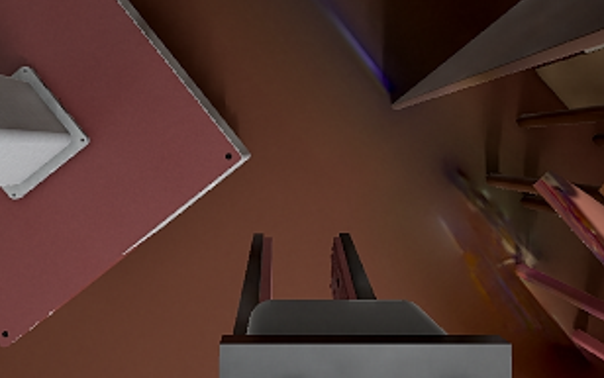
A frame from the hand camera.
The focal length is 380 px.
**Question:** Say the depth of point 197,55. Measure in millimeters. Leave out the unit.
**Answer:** 960

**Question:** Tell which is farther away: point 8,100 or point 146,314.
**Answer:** point 146,314

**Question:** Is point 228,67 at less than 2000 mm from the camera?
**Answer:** yes

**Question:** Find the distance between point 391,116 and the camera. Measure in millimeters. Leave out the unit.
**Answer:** 1020

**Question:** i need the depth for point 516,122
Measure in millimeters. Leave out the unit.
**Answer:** 1046

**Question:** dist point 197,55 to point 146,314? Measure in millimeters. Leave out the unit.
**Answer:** 704

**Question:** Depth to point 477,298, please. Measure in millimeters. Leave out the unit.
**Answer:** 1096

